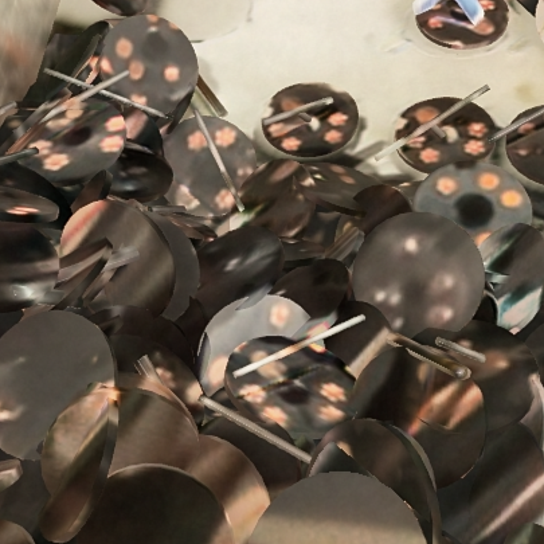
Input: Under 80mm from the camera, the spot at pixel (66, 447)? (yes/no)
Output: No
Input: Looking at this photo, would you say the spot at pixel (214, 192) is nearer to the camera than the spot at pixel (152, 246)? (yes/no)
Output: No
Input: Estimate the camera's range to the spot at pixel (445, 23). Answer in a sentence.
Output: In camera coordinates, the spot at pixel (445, 23) has a depth of 275mm.
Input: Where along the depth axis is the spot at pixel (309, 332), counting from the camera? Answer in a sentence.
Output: The camera is separated from the spot at pixel (309, 332) by 197mm.
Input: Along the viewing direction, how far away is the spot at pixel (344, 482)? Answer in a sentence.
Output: Measured from the camera, the spot at pixel (344, 482) is 136mm away.
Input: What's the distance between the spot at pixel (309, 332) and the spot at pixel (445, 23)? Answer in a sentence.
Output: The straight-line distance between the spot at pixel (309, 332) and the spot at pixel (445, 23) is 118mm.
